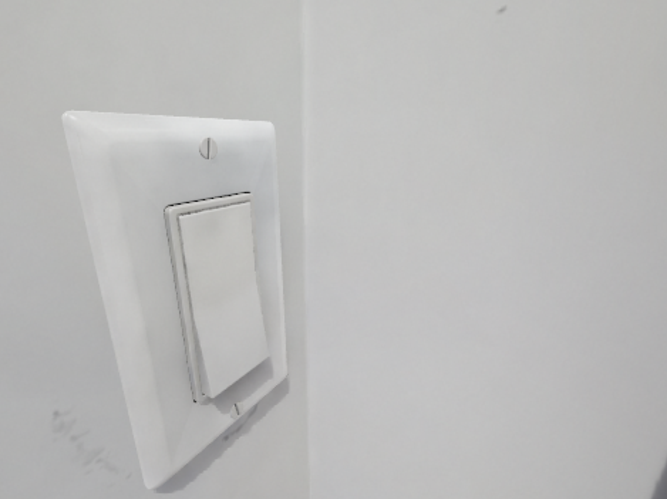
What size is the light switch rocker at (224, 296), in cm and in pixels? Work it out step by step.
Real span ≈ 6.2 cm
Edges: (212, 207), (237, 380)
Span in pixels = √((237 − 212)² + (380 − 207)²) = 175 px
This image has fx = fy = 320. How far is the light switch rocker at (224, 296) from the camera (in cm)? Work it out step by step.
Distance = focal length × real span ÷ span in pixels = 320 × 6.2 ÷ 175 = 11.3 cm
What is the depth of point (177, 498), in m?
0.120
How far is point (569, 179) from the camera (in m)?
0.095
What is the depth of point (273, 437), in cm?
16.6
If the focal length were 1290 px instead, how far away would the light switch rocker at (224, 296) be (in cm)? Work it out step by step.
Distance = focal length × real span ÷ span in pixels = 1290 × 6.2 ÷ 175 = 45.7 cm
